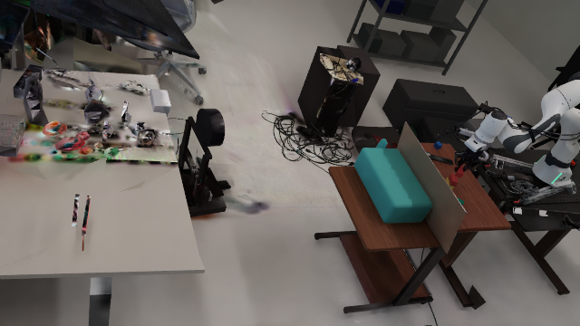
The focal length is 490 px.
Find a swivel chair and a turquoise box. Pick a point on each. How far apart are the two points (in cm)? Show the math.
Swivel chair: at (198, 98), depth ≈ 354.3 cm
Turquoise box: at (387, 183), depth ≈ 229.2 cm
Gap across the image ≈ 125.8 cm
Depth gap = 354.3 - 229.2 = 125.1 cm
Distance = √(gap across the image² + depth gap²) = √(125.8² + 125.1²) = 177.4 cm
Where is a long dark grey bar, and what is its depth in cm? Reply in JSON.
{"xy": [525, 212], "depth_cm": 244.0}
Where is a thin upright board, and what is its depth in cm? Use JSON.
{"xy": [441, 223], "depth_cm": 224.1}
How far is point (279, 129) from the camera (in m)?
3.619
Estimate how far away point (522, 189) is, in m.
2.480
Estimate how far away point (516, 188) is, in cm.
251.4
